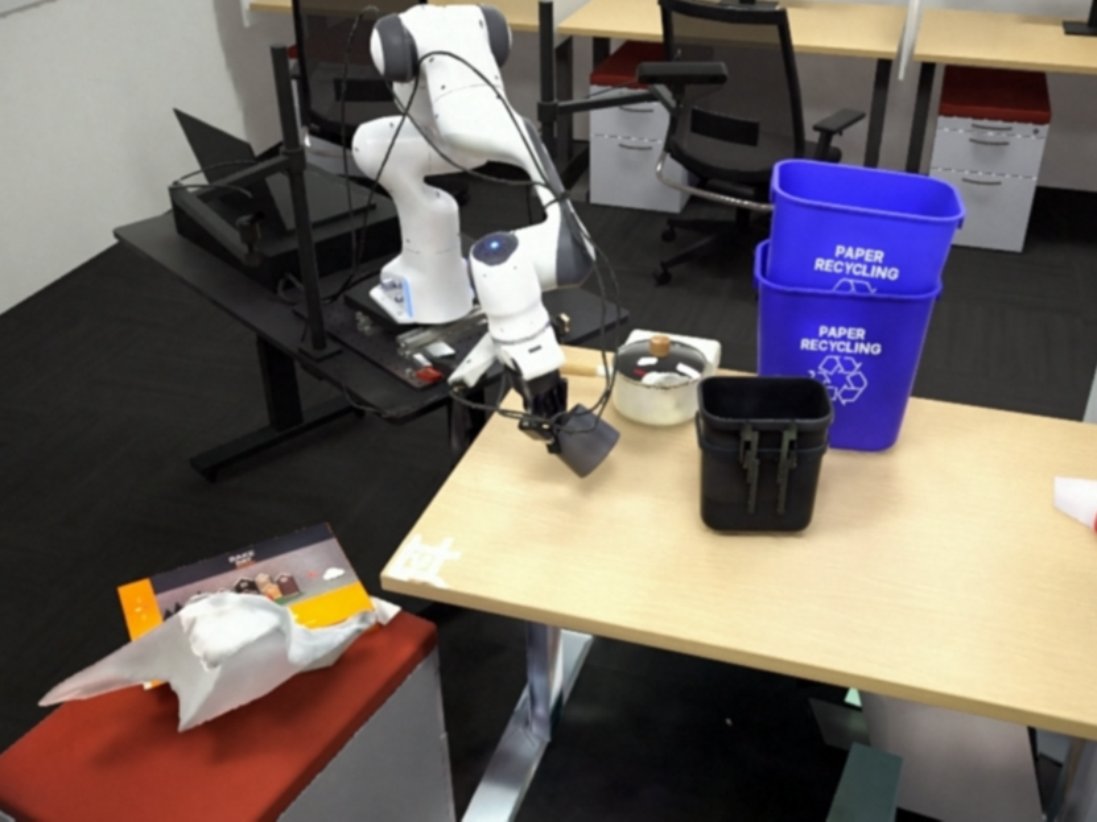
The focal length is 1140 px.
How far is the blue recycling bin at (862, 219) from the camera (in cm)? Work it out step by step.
Actual size ≈ 26.8 cm
Edge pixels: (772, 221), (953, 236)
Size in pixels = √((953 − 772)² + (236 − 221)²) = 182 px
Depth = focal length × actual size ÷ size in pixels = 1140 × 26.8 ÷ 182 = 167.9 cm
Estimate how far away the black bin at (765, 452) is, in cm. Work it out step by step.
Actual size ≈ 18.7 cm
Edge pixels: (765, 376), (765, 501)
Size in pixels = 501 − 376 = 125 px
Depth = focal length × actual size ÷ size in pixels = 1140 × 18.7 ÷ 125 = 170.5 cm
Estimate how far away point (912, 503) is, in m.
1.799
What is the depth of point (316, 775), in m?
1.619
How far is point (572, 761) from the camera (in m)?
2.299
